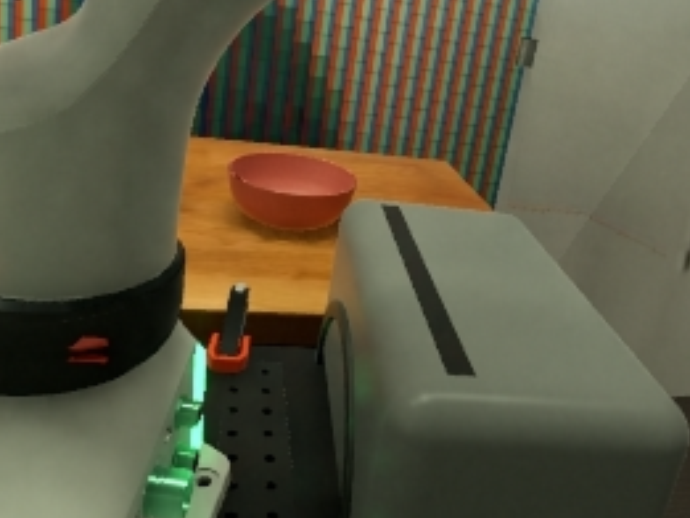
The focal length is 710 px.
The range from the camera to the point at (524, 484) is 360 millimetres.
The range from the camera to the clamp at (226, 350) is 583 millimetres.
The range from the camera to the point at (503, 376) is 371 millimetres.
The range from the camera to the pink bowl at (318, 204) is 871 millimetres.
